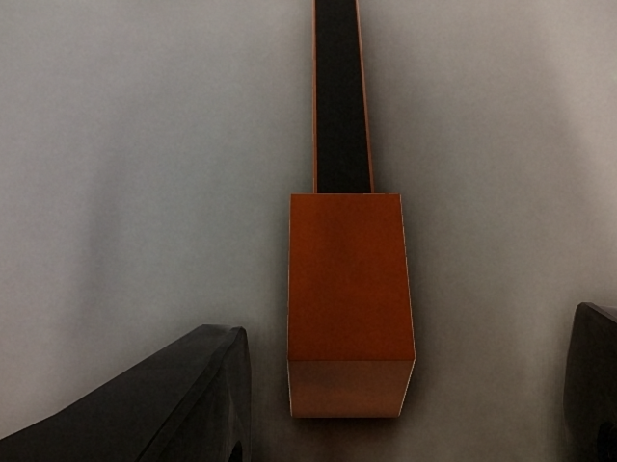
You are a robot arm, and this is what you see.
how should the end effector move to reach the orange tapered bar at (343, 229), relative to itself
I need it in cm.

It needs 0.5 centimetres left, 1.4 centimetres up and 1.0 centimetres forward.

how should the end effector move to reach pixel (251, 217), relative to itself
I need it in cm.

It needs 1.8 centimetres left, 0.6 centimetres up and 3.3 centimetres forward.

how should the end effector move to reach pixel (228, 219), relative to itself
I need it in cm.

It needs 2.2 centimetres left, 0.6 centimetres up and 3.2 centimetres forward.

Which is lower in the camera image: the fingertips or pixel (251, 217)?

The fingertips are lower in the camera image.

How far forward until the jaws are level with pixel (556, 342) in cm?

1.5 centimetres ahead.

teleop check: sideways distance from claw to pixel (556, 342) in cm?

2.5 centimetres right.

